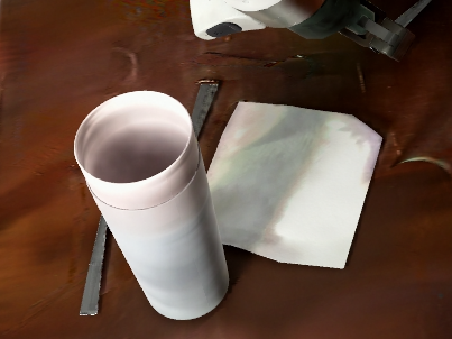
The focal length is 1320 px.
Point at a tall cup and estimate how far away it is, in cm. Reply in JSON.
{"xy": [181, 265], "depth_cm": 102.9}
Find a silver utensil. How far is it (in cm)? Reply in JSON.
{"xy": [208, 99], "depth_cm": 123.7}
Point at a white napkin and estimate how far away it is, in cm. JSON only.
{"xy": [260, 188], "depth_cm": 115.5}
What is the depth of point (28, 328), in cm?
113.3
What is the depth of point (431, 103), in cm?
117.7
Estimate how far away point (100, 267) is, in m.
1.14
